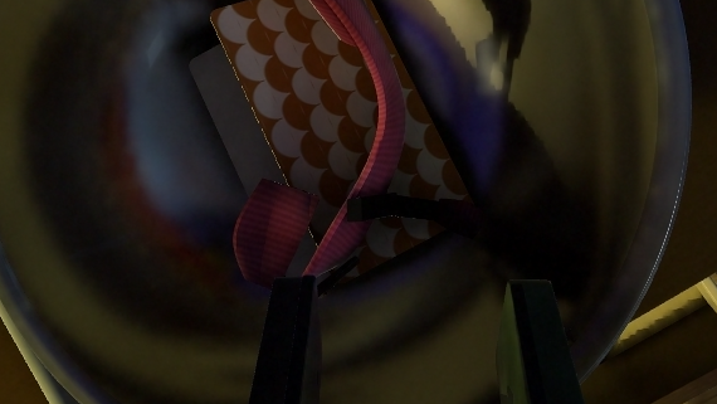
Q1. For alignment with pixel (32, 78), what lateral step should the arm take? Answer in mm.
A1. left 111

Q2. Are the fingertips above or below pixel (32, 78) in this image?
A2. Below.

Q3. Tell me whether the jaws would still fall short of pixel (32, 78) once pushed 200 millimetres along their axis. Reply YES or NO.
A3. NO.

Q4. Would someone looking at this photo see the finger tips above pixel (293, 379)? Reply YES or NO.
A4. YES.

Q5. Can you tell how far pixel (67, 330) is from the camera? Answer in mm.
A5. 188

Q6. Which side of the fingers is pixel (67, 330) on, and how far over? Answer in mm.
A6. left 93

